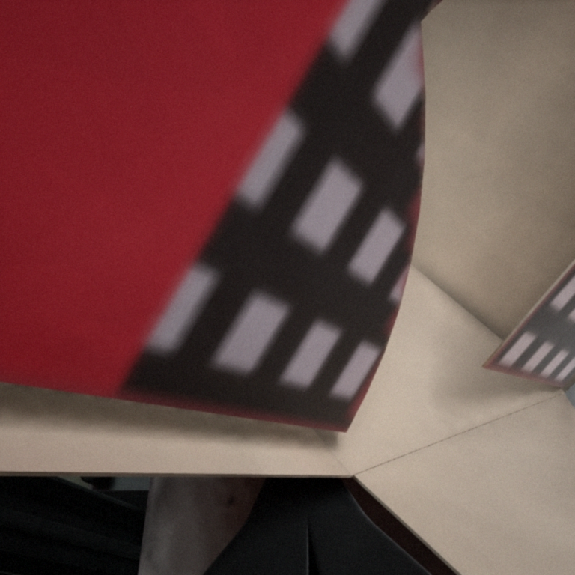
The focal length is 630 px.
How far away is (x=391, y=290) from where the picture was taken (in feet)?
0.24

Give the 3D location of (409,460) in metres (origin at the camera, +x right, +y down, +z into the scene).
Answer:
(0.018, 0.025, 0.092)

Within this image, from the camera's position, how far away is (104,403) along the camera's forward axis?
54 millimetres

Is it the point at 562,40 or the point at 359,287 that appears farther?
the point at 562,40

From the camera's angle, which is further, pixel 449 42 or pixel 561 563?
pixel 449 42

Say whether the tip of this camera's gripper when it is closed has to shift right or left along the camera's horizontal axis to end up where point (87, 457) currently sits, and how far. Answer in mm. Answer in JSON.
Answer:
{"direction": "left", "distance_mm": 17}

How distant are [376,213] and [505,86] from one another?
11.8cm

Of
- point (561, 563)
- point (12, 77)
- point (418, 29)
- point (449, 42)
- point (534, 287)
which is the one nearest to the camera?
point (12, 77)

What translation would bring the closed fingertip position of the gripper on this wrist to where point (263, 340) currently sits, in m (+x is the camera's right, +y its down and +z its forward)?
(-0.004, -0.026, -0.055)

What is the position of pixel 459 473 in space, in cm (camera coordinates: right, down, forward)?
(2.5, 2.8, 9.3)

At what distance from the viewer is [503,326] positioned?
0.15 metres

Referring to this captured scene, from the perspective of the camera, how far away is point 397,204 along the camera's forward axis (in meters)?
0.07

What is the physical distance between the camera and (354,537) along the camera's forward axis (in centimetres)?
7.2

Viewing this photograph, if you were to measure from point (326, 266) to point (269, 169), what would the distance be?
15mm

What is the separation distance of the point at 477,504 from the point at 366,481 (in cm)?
1.7

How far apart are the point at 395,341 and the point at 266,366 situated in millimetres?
66

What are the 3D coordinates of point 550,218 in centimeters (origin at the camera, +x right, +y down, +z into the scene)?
(6.3, -1.7, 15.0)

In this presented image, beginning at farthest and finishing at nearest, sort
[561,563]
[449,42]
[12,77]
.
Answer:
[449,42] > [561,563] > [12,77]

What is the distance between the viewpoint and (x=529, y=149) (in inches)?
6.13

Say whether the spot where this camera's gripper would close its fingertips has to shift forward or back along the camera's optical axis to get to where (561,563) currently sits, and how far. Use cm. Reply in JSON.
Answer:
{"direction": "back", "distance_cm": 3.2}

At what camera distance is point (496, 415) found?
0.12 m

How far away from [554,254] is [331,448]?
9.0cm

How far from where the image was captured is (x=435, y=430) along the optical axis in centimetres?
10.2

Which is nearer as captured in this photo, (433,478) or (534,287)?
(433,478)

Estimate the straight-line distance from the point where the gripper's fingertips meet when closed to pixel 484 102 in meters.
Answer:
0.11

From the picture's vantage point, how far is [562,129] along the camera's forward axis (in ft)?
0.50
